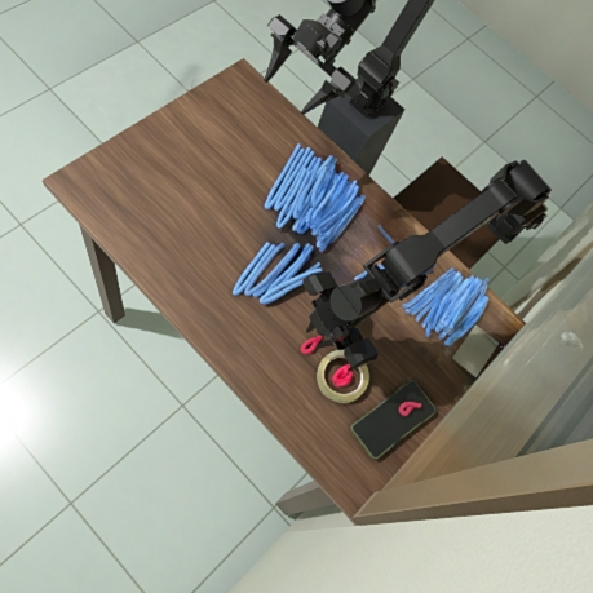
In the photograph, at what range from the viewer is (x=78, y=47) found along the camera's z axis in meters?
2.24

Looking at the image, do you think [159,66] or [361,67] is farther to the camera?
[159,66]

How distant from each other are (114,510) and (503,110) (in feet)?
7.17

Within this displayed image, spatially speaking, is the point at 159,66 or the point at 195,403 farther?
the point at 159,66

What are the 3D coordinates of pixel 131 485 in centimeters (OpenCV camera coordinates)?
(-47.8, 54.4, 168.1)

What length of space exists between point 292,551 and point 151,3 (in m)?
2.17

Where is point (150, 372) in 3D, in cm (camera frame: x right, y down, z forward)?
(-45.6, 23.8, 181.5)

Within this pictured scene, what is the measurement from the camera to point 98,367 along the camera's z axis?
178.9 centimetres

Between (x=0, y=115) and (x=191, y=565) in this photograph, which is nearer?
(x=191, y=565)

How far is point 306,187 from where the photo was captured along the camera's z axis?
125.8 cm

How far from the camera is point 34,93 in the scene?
6.953 ft

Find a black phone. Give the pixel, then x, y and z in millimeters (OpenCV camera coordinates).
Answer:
(376,432), at (149, 252, 1096)

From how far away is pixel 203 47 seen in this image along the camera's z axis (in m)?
2.36

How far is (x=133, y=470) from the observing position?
169.7 cm

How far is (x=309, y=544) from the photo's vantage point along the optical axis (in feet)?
4.12

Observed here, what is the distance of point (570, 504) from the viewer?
0.49 m

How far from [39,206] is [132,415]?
79.0 cm

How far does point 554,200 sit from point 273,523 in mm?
1680
